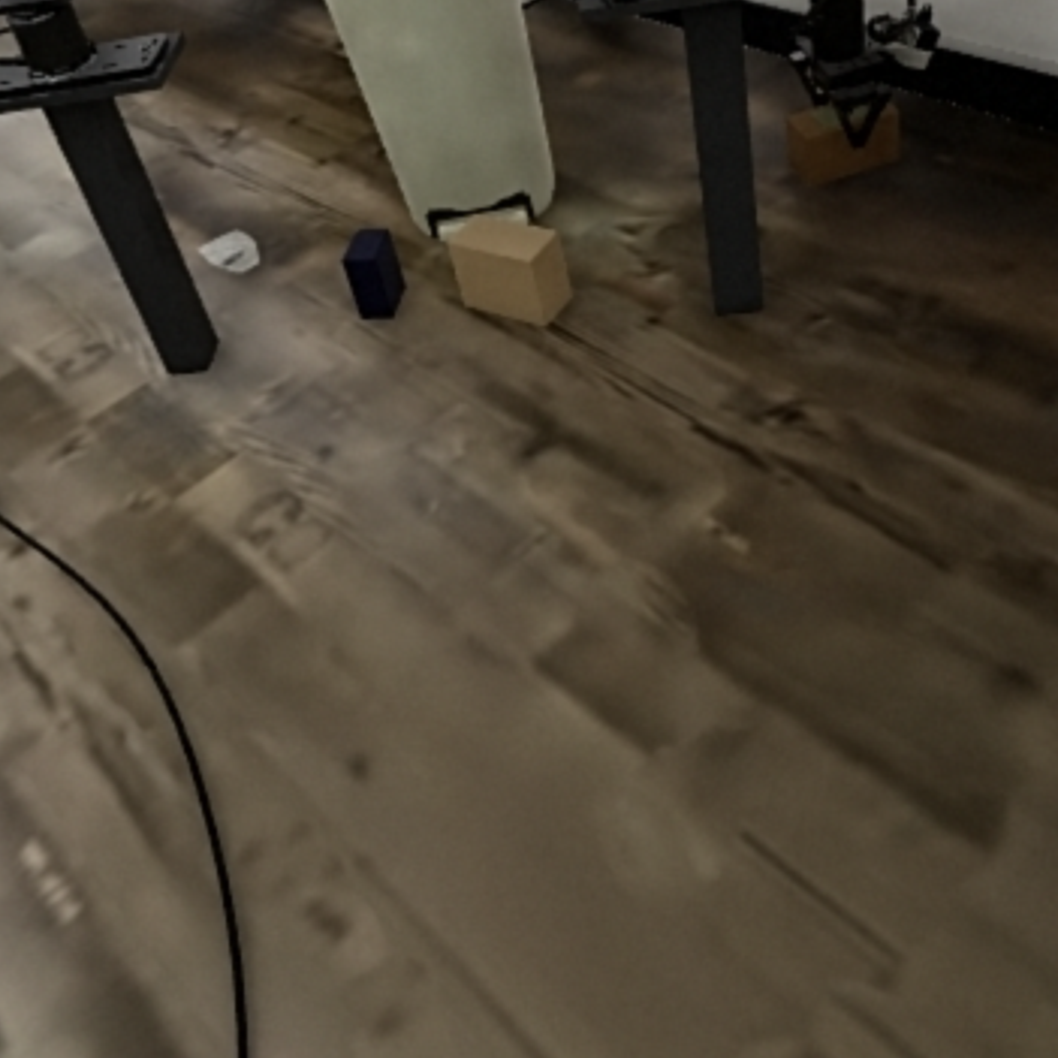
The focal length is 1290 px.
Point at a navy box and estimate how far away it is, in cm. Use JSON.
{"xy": [375, 284], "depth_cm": 144.0}
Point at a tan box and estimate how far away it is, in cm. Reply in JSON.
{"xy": [510, 260], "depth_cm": 135.9}
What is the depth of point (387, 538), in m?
1.211
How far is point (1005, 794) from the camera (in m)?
0.899
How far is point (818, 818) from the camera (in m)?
0.914
